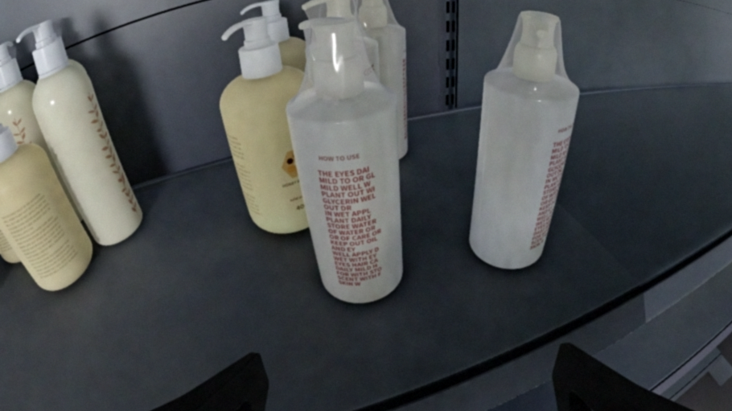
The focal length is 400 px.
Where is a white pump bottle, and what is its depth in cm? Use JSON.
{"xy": [337, 69], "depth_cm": 17.3}
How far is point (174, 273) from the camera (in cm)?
28.0
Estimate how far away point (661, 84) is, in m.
0.648
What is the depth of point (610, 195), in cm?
35.5
